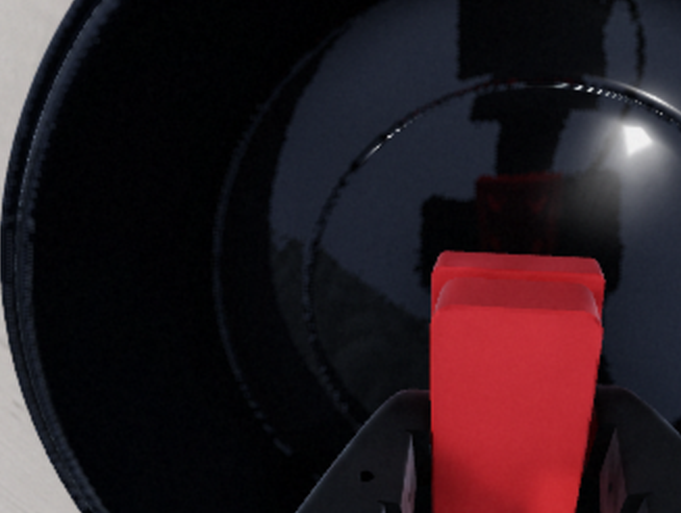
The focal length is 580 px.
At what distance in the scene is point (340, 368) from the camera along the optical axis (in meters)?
0.106

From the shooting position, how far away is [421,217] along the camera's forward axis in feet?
0.300

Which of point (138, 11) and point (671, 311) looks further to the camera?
point (671, 311)

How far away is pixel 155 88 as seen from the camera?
0.224 feet

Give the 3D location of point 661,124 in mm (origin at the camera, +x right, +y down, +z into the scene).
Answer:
(47, -20, 75)

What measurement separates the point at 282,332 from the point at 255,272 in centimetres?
1.2

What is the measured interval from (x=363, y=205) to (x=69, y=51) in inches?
2.08

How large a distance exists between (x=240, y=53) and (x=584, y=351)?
0.188 feet

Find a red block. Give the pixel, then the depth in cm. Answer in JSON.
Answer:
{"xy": [530, 411], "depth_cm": 5.7}

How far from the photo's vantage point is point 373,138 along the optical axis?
0.089 metres

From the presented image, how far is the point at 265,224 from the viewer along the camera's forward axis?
10.0 cm

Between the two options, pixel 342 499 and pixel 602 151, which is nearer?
pixel 342 499

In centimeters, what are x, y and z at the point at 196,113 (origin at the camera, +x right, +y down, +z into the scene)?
(-2.1, -2.0, 8.0)

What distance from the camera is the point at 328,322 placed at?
104 millimetres

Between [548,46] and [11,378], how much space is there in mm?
155

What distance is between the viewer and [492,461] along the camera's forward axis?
0.060m

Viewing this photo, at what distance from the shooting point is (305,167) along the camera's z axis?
0.309ft
